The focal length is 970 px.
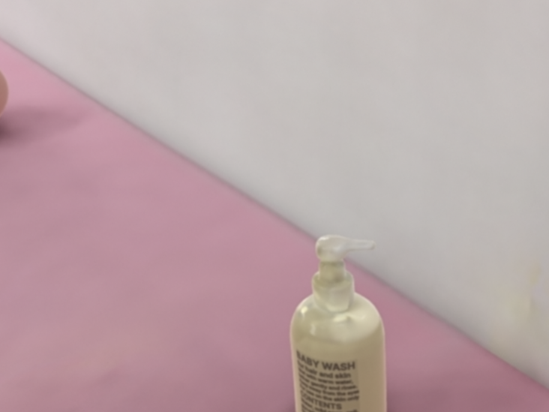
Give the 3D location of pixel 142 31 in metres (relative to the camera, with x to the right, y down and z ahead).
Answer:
(-0.157, -0.210, 1.184)

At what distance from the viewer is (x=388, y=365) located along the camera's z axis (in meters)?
0.83

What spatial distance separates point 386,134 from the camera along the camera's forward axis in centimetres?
87.8

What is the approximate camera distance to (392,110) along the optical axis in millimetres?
862

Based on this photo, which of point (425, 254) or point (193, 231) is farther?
point (193, 231)

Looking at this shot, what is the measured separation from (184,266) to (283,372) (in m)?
0.20

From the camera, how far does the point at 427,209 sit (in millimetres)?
862

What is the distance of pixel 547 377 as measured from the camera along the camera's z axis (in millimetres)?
798

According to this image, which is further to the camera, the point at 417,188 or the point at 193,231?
the point at 193,231

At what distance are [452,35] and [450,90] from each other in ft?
0.15

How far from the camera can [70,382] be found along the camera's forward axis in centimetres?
82.9

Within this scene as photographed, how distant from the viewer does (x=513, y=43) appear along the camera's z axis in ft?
2.39

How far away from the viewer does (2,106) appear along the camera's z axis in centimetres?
123.6

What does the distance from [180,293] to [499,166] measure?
34.2 cm

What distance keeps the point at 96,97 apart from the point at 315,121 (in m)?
0.48

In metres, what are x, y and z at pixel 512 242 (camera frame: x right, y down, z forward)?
(0.196, 0.029, 0.785)

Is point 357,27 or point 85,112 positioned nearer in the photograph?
point 357,27
